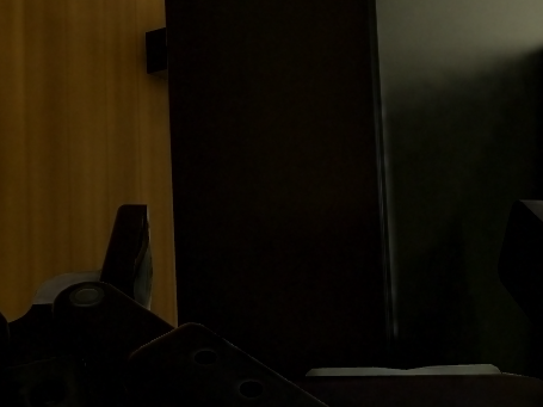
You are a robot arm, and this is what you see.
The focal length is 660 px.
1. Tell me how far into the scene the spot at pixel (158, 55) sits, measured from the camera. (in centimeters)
79 cm
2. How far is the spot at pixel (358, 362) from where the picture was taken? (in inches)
5 in
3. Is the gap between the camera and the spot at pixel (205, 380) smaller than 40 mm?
No
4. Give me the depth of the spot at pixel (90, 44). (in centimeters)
71 cm
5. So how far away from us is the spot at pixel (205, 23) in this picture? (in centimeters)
15 cm
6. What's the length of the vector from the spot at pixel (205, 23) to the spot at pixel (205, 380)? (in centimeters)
9 cm
